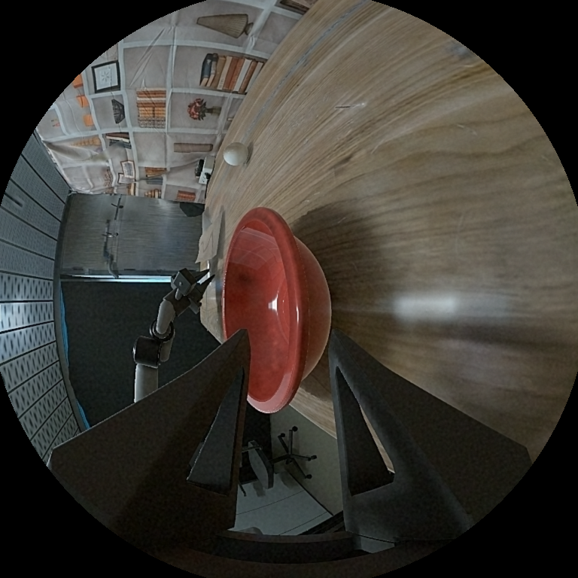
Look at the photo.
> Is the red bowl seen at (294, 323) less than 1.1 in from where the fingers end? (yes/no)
yes
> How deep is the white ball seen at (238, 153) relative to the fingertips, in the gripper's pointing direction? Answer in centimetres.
33.3 cm
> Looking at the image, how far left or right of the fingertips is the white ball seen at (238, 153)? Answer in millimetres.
91 mm to the left
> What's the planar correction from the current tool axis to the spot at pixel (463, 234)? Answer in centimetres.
8.0 cm to the right, 4.7 cm up
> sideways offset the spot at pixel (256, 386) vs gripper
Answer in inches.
1.1 in to the left
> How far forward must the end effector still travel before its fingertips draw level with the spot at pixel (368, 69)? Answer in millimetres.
110 mm
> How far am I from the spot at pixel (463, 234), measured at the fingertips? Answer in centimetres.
9.3 cm
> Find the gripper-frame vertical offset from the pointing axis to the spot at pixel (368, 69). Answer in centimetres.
17.4 cm up
